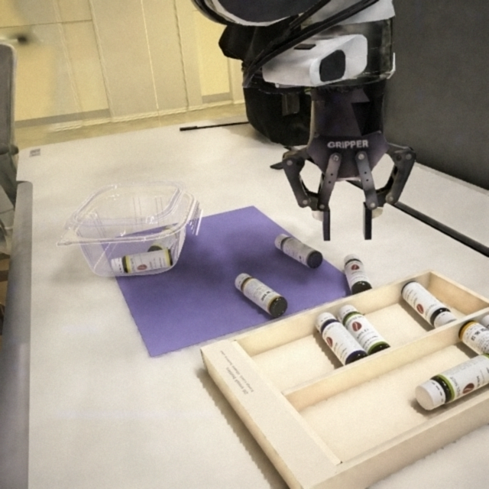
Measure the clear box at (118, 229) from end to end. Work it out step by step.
Real size ~ 17.7 cm
Edges: (65, 232), (200, 225)
Size in the image = sqrt((200 - 65)**2 + (232 - 225)**2) = 135 px
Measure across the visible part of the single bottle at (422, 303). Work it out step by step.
Real size ~ 2.3 cm
Edges: (416, 310), (431, 294)
Size in the image = sqrt((431 - 416)**2 + (310 - 294)**2) = 22 px
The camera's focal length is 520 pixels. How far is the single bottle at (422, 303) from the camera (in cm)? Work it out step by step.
Distance from the camera = focal length * real size / size in the image = 520 * 2.3 / 22 = 54.4 cm
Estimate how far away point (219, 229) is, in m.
0.81
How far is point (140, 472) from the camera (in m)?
0.40
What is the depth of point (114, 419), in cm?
45.8
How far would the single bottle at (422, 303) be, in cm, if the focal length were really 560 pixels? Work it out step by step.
Distance from the camera = focal length * real size / size in the image = 560 * 2.3 / 22 = 58.5 cm
